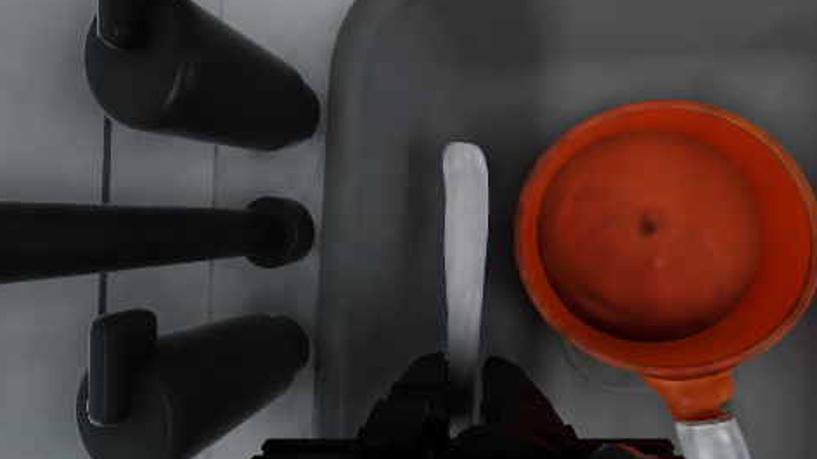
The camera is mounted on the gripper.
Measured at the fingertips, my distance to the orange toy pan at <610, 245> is 2.9 inches.
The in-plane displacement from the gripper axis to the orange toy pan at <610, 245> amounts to 2.2 inches to the right and 1.8 inches up.
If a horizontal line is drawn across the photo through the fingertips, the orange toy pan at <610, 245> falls above it.
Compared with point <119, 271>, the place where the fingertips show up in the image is lower.
